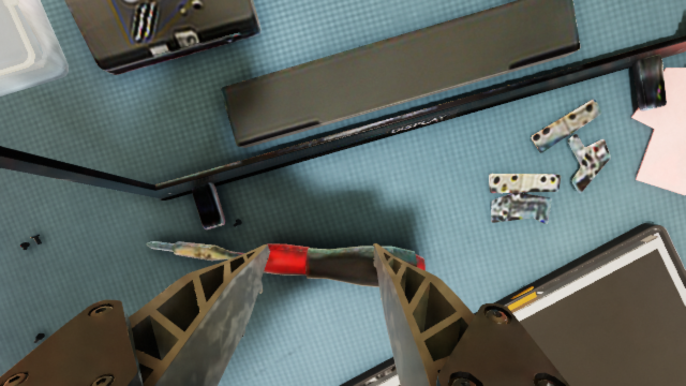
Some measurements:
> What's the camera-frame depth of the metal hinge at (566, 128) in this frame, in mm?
approximately 173 millimetres
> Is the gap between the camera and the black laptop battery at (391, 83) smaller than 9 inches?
yes
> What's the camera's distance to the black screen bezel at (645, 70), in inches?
approximately 7 inches
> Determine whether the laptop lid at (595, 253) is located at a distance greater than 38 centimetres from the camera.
no
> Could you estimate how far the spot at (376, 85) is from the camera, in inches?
approximately 6 inches
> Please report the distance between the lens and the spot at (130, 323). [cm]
approximately 7 centimetres
